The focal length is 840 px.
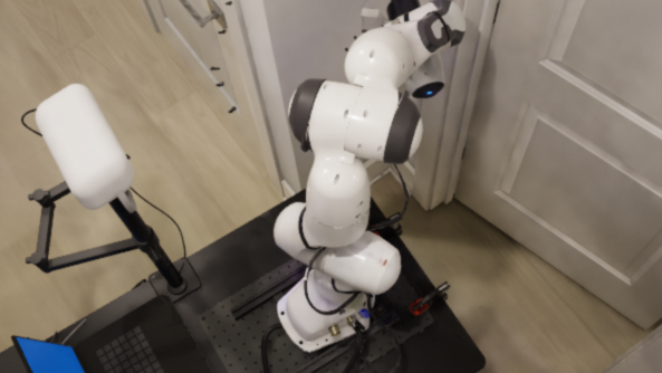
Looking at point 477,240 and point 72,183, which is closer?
point 72,183

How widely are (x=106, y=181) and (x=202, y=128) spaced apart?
5.849ft

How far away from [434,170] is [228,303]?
910mm

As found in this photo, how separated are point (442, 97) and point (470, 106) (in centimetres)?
14.2

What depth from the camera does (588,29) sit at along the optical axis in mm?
1738

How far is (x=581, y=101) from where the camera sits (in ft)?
6.39

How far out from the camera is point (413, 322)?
1.92 metres

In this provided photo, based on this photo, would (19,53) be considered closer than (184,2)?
No

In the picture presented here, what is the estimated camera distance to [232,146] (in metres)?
3.03

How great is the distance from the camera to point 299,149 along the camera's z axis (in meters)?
2.41

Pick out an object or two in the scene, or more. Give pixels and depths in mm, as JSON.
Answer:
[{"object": "white rounded box", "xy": [80, 117], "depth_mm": 1318}]

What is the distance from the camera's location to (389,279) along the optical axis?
5.056 feet

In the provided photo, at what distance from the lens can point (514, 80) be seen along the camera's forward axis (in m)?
2.07

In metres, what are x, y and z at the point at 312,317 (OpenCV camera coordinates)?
(-0.041, 0.282, 1.803)

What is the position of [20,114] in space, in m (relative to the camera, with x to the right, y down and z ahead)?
(-1.152, -0.267, 3.128)

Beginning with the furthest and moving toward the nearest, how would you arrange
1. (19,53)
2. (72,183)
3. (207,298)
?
1. (19,53)
2. (207,298)
3. (72,183)

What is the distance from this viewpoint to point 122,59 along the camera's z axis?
3203mm

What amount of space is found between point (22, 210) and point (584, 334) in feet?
6.44
